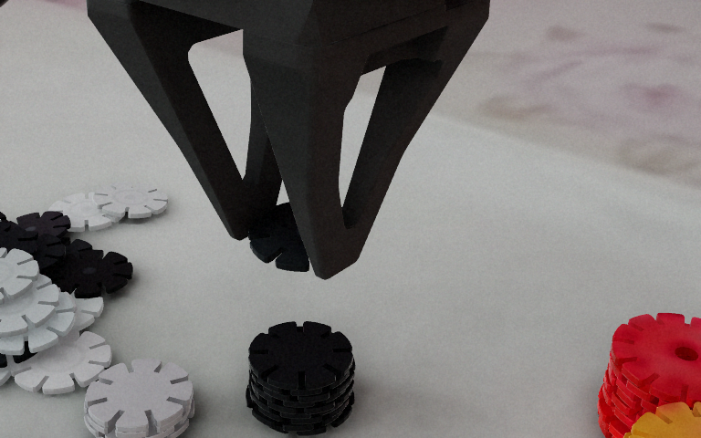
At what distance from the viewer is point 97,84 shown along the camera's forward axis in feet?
1.731

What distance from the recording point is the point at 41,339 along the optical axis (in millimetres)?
299

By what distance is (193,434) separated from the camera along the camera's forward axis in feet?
0.905

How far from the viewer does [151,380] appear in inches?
11.13

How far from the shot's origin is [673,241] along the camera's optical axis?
0.386 m

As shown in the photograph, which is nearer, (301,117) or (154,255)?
(301,117)

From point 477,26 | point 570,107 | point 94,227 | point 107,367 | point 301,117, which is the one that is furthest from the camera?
point 570,107

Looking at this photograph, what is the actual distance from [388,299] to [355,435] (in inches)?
2.95

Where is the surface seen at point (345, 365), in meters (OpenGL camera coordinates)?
(-0.001, -0.044, -0.273)

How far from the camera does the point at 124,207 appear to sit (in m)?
0.388

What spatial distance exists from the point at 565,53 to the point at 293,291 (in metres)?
0.330

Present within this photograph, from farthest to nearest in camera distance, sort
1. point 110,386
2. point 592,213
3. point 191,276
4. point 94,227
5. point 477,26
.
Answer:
1. point 592,213
2. point 94,227
3. point 191,276
4. point 110,386
5. point 477,26

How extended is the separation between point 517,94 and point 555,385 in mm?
265

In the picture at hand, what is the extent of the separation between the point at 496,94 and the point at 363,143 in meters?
0.309

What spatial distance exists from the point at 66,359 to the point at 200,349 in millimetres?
44

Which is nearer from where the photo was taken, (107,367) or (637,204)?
(107,367)

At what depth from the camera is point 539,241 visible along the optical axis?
383 millimetres

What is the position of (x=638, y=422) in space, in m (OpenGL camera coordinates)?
(0.075, -0.053, -0.239)

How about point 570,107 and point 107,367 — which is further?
point 570,107

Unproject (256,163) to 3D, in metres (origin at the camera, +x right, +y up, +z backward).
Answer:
(-0.026, 0.016, -0.259)

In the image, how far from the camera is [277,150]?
209 mm

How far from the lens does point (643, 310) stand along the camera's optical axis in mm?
340

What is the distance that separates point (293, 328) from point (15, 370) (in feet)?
0.299
